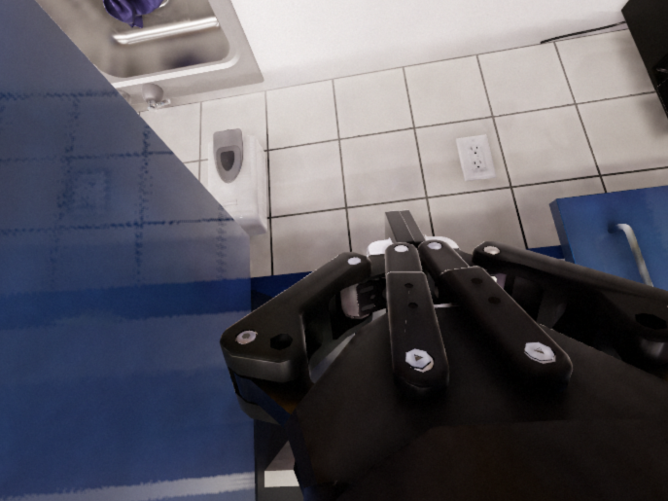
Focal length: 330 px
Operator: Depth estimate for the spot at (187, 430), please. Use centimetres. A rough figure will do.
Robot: 24
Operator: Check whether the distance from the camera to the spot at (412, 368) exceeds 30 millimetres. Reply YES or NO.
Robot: YES
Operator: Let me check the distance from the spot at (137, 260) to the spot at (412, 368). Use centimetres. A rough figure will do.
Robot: 18
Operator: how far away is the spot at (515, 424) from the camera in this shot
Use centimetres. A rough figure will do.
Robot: 4
